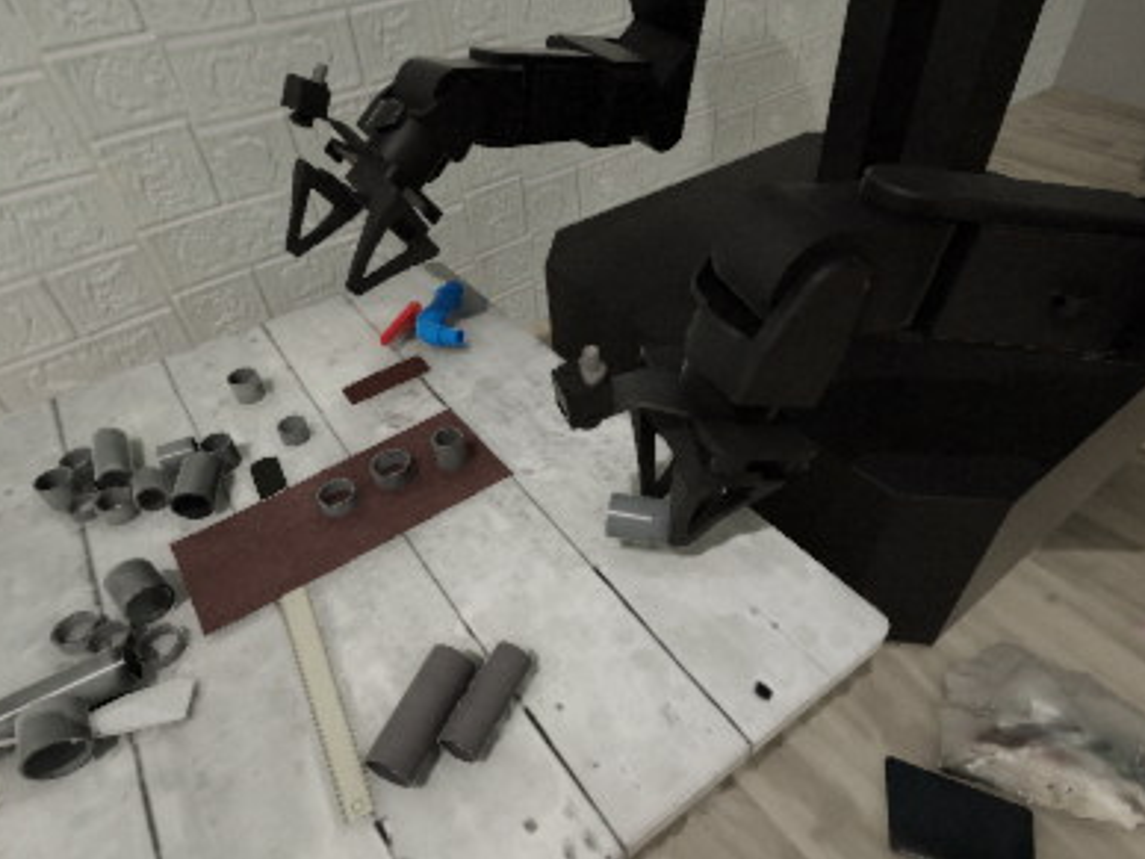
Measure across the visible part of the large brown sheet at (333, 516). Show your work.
True size ≈ 22.8 cm
Edge pixels: (186, 590), (483, 442)
Apparent size = √((483 - 186)² + (590 - 442)²) = 332 px
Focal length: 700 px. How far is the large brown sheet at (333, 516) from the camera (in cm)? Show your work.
Depth = focal length × true size / apparent size = 700 × 22.8 / 332 = 48.1 cm
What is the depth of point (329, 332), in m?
0.682
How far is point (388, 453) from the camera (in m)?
0.532
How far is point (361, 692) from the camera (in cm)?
40.9
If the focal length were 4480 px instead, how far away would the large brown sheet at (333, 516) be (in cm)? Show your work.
Depth = focal length × true size / apparent size = 4480 × 22.8 / 332 = 307.7 cm
